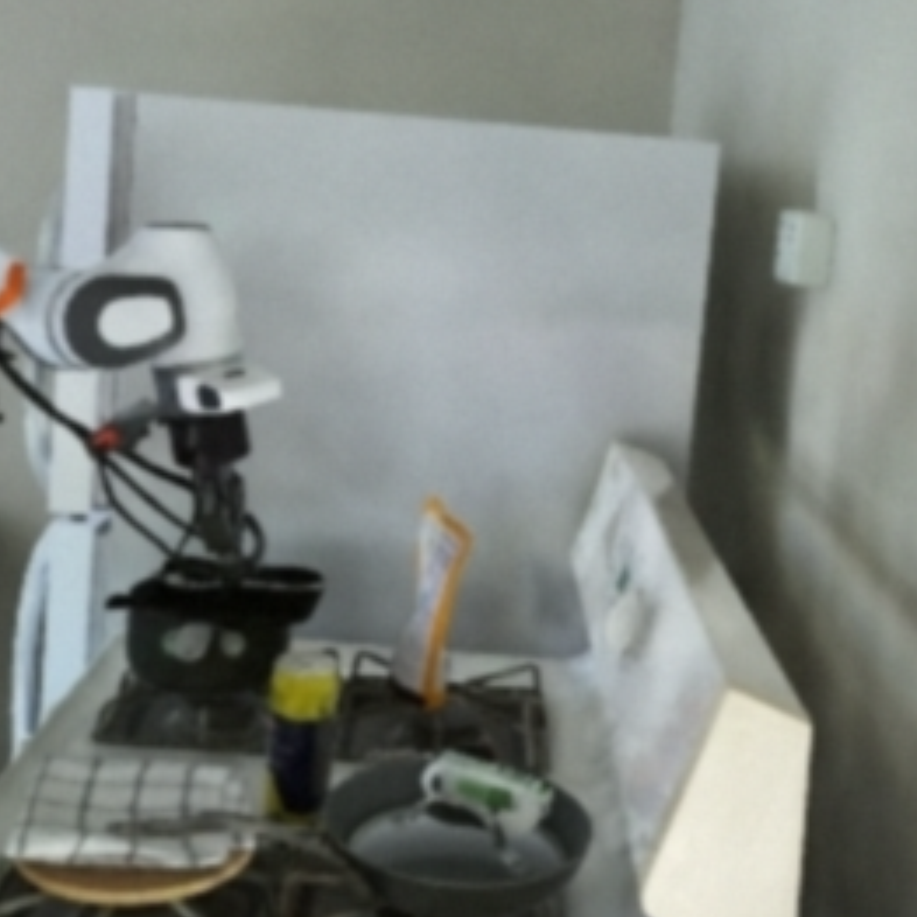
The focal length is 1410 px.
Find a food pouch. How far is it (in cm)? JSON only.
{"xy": [435, 551], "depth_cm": 141.7}
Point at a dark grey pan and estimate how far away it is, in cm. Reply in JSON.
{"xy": [453, 897], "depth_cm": 97.9}
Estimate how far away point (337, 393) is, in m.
1.638
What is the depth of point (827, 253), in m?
1.518
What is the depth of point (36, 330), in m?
1.305
